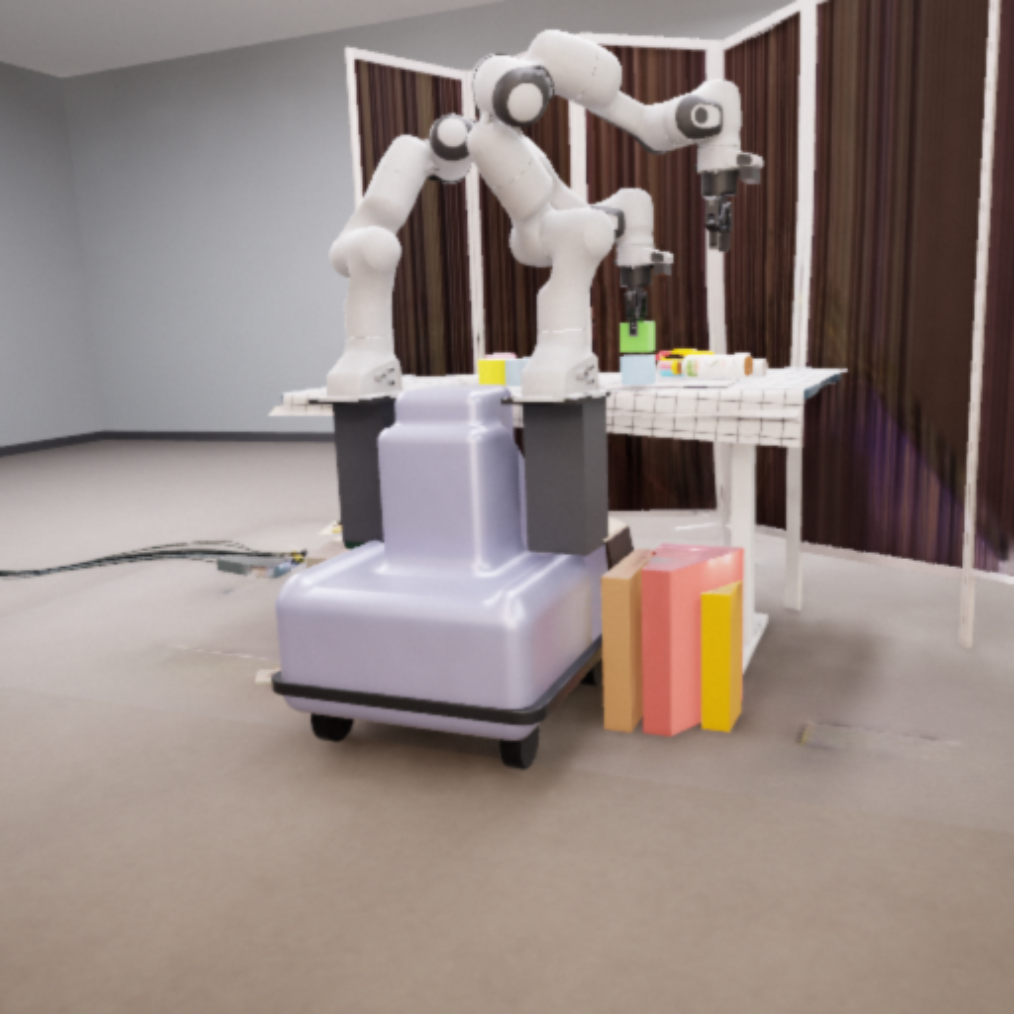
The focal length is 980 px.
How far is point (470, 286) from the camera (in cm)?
351.4
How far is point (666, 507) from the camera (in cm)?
338.7
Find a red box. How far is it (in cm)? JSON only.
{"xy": [664, 698], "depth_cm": 211.6}
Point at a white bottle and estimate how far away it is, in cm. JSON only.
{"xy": [723, 363], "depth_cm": 252.2}
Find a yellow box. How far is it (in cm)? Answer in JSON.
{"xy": [727, 599], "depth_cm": 208.4}
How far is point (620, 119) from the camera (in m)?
2.032
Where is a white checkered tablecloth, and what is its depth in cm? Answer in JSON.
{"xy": [634, 408], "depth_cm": 227.3}
